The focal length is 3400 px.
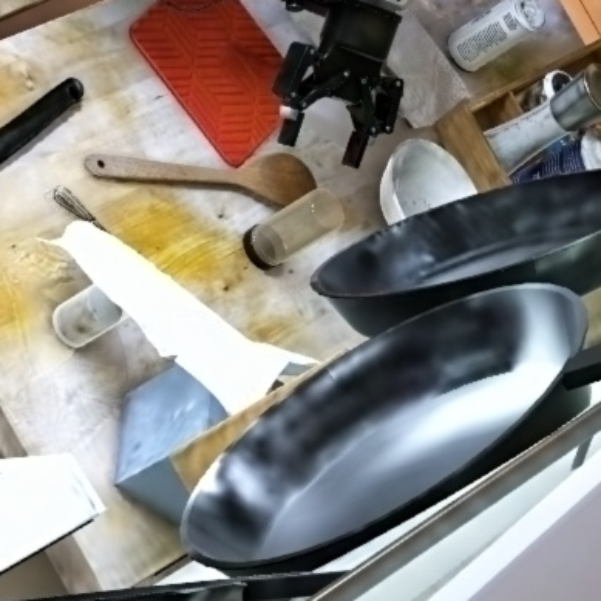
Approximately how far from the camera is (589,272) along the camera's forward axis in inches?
95.33

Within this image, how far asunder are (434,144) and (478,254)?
43.40 inches

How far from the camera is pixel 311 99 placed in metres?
3.462

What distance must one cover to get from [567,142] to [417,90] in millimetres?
184

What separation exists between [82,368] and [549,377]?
3.927 ft

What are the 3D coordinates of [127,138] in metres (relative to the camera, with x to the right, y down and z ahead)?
(-0.177, -0.165, 3.461)

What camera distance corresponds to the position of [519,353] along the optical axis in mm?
2168

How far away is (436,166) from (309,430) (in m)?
1.559

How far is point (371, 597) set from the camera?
164.6 cm

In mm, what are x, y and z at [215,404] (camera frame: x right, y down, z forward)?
(-80, 97, 3181)

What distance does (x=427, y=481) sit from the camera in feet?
6.910

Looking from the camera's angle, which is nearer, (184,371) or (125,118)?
(184,371)

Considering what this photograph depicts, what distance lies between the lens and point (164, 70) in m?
3.539

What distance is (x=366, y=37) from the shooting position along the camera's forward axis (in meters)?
3.463

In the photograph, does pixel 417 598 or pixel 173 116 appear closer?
pixel 417 598

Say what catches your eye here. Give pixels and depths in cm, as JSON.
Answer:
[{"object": "white cloth", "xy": [116, 271], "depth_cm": 321.0}, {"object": "glass", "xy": [300, 215], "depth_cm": 346.4}, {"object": "wooden spoon", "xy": [261, 175], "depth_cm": 357.3}]

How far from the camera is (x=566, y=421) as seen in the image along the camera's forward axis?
2.012 metres

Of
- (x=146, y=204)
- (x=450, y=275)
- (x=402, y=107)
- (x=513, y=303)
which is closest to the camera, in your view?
(x=513, y=303)
